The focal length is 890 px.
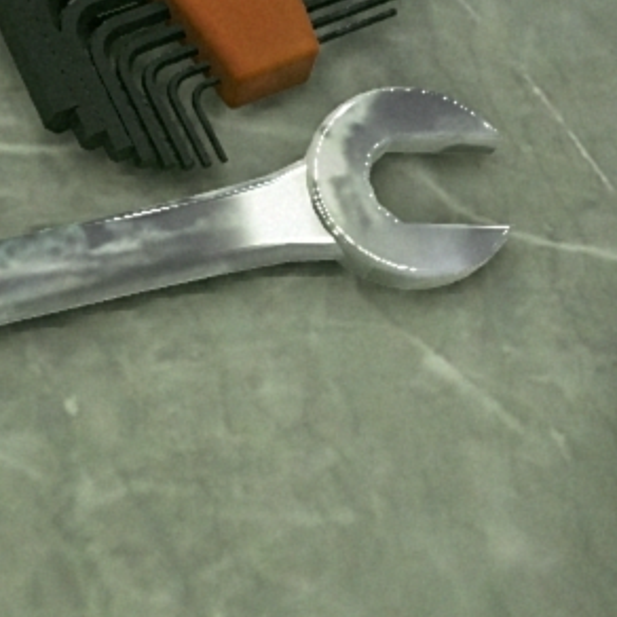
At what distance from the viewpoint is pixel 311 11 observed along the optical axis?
0.557 ft

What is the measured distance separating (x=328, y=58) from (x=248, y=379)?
66 millimetres

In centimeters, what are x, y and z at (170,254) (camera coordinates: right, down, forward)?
(-2.3, -0.9, 14.8)

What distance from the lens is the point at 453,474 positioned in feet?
0.505

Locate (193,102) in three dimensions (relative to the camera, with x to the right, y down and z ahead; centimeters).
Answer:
(-2.1, -3.7, 15.9)

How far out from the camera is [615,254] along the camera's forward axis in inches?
6.83

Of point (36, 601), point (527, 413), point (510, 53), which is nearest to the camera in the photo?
point (36, 601)

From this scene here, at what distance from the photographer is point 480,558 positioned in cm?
15.0

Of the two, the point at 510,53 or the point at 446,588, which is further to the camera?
the point at 510,53

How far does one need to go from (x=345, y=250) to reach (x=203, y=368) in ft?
0.104

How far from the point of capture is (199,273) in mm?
149

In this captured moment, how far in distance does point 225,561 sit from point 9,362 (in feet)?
0.156

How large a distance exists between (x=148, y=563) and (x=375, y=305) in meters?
0.059

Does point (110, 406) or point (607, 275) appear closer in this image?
point (110, 406)

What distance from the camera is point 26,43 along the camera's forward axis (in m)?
0.152

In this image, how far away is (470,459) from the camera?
15.5 centimetres

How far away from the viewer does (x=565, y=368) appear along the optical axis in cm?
16.4
